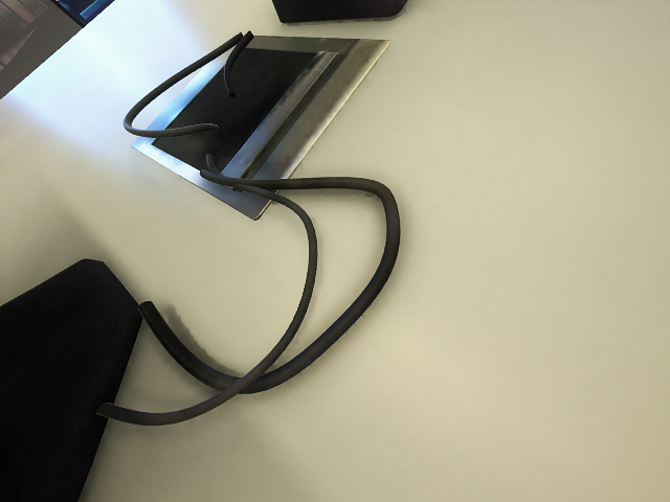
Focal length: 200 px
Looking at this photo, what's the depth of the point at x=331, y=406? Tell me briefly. Approximately 7.0 centimeters.
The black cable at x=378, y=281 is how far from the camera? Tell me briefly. Somewhere near 7.4 centimeters.
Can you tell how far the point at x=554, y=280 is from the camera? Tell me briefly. Somewhere near 6.6 centimeters.
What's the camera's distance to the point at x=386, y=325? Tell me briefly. Its depth is about 7.4 centimeters.
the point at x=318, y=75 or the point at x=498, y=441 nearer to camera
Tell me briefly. Looks like the point at x=498, y=441.
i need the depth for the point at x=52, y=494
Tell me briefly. Close to 7.4 centimeters.
